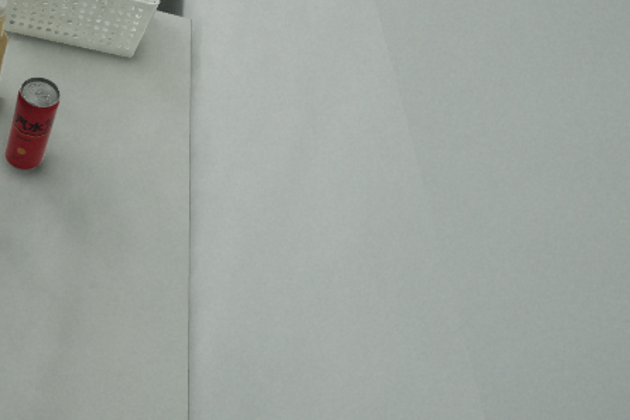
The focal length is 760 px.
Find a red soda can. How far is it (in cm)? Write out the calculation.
Position in the image: (33, 146)
Opposite edges: (12, 118), (52, 130)
Span in the image = sqrt((52 - 12)**2 + (130 - 118)**2) = 42 px
True span ~ 5.6 cm
Depth = focal length * true span / span in the image = 760 * 5.6 / 42 = 101.3 cm
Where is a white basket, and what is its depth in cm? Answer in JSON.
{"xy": [79, 6], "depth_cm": 126.6}
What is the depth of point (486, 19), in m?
0.522
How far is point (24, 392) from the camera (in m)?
0.909
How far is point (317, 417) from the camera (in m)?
0.630
